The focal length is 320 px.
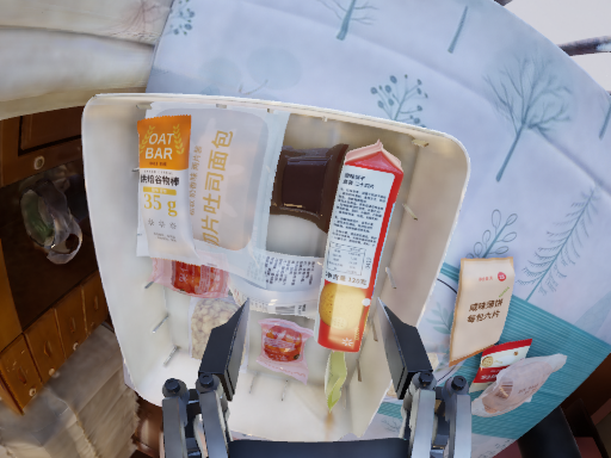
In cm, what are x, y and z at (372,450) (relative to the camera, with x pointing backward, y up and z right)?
(-8.0, -6.9, 2.1)

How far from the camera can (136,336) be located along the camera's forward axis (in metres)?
0.286

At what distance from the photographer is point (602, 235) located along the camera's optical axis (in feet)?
0.763

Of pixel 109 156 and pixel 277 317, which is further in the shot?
pixel 277 317

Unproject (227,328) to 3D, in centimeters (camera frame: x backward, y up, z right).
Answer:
(-13.5, -4.5, -3.5)

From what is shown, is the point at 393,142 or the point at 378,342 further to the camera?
the point at 378,342

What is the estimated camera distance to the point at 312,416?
1.029 ft

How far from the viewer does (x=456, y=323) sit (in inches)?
10.95

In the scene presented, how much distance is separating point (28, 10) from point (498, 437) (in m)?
0.697

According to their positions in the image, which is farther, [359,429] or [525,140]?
[359,429]

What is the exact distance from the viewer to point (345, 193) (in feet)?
0.641

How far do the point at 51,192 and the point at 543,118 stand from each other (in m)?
1.265

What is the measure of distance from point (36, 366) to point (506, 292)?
1.323 meters

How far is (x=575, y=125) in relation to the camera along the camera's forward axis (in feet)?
0.659

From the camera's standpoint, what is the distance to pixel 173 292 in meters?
0.330

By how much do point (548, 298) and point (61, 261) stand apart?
4.462 ft

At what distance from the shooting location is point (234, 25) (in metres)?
0.216
